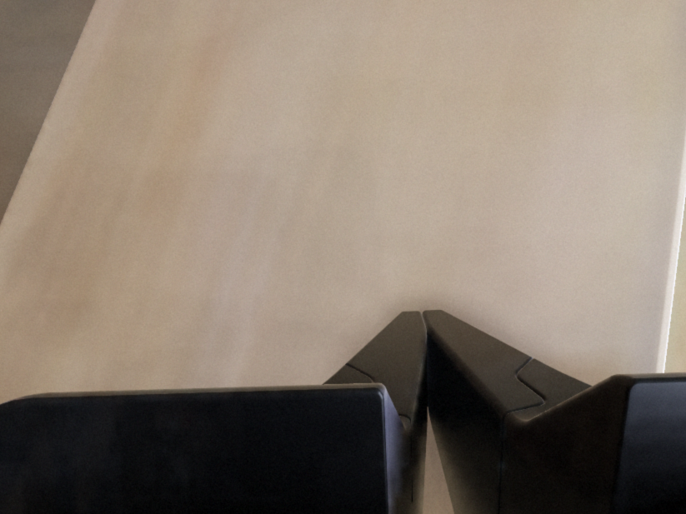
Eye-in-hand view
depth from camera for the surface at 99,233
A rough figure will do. 16 centimetres
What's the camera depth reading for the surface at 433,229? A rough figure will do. 12 centimetres
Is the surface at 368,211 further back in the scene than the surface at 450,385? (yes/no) yes
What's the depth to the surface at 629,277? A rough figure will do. 10 centimetres
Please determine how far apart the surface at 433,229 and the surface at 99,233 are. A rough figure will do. 10 centimetres
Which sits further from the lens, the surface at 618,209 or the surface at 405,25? the surface at 405,25
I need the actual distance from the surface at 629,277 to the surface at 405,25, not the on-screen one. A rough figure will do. 9 centimetres
